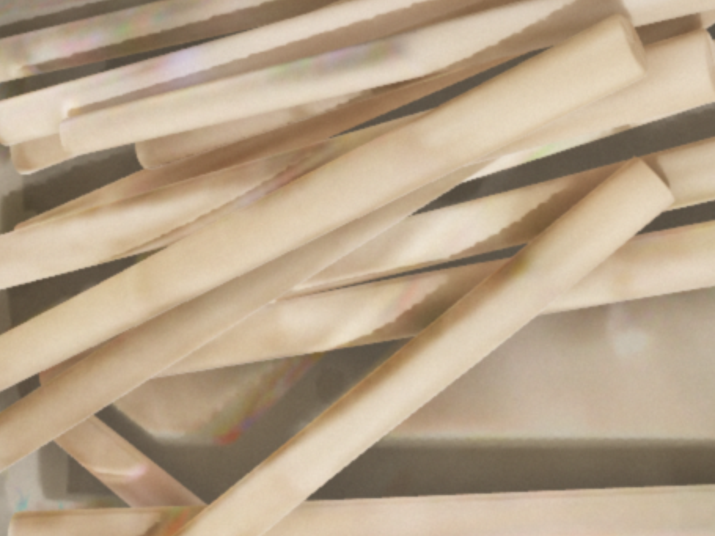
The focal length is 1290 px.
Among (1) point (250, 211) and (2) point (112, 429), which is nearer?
(1) point (250, 211)

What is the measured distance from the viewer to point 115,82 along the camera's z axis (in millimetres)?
372

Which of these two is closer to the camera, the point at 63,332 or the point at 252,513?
the point at 252,513

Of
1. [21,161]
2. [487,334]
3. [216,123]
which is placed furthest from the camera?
[21,161]

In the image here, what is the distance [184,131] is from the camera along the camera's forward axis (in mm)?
361

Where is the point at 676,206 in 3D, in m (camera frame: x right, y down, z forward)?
(0.075, -0.014, 0.310)

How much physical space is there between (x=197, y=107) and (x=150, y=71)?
29 mm

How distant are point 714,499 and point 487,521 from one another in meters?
0.05

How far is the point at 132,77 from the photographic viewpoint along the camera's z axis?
1.213 feet

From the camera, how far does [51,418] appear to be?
35.1 centimetres

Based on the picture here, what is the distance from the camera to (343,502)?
31.5 centimetres

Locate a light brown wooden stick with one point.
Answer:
(208, 264)

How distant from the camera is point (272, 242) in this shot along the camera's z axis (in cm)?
31.8

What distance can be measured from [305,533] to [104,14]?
0.599 ft

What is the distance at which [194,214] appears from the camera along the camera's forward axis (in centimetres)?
34.3

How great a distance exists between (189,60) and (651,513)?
17.6 cm

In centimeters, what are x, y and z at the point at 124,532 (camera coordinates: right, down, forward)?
(-6.1, 6.9, 33.4)

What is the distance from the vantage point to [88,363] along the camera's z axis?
0.35 meters
